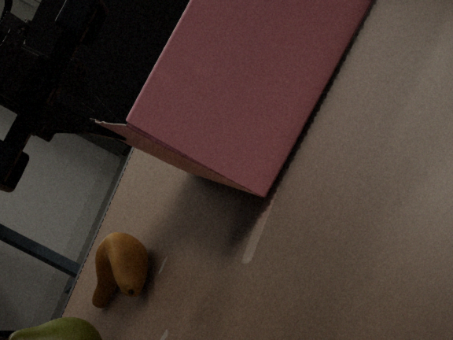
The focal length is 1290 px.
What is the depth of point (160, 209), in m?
1.297
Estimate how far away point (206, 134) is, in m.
0.927
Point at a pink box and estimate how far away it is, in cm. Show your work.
Pixel: (248, 59)
Endpoints: (173, 30), (314, 107)
Size in pixels = sqrt((314 - 173)^2 + (107 - 30)^2) = 161 px
Physical size: about 11.7 cm
Distance from the camera = focal length * physical size / size in pixels = 1290 * 11.7 / 161 = 93.7 cm
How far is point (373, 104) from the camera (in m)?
0.829
